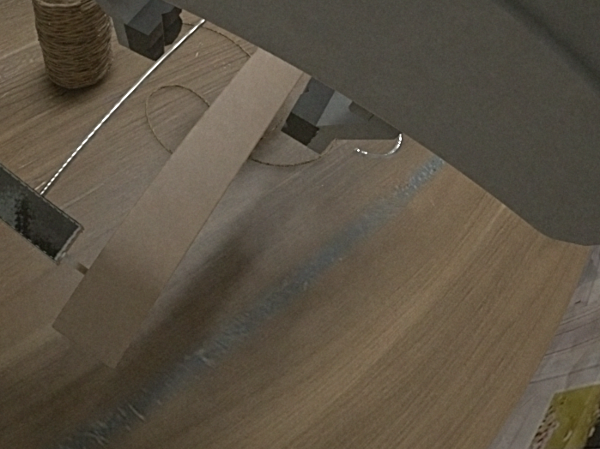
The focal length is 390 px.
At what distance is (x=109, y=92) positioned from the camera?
0.327 meters

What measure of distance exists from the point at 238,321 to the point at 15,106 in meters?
0.285

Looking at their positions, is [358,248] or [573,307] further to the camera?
[573,307]

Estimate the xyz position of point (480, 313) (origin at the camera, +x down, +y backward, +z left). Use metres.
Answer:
(0.093, -0.375, -0.188)

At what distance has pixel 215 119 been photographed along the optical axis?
6.57 inches

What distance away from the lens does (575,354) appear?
34.8 cm

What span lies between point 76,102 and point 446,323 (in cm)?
40.9

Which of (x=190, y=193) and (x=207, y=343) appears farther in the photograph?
(x=207, y=343)

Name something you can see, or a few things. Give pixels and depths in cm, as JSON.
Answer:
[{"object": "light brown bar", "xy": [149, 248], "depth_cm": 13.9}]

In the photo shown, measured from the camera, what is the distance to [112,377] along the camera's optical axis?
0.811 ft

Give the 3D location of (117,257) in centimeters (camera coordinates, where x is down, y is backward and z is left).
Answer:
(1.3, -13.3, 6.6)

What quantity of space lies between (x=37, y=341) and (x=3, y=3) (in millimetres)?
395

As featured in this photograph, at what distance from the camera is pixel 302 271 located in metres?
0.328

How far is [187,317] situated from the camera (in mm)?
283

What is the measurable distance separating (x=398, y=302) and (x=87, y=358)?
0.264 m

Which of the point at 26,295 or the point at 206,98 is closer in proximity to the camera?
the point at 26,295

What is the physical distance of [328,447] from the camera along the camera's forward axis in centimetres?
28.0

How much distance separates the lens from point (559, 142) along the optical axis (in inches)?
2.14
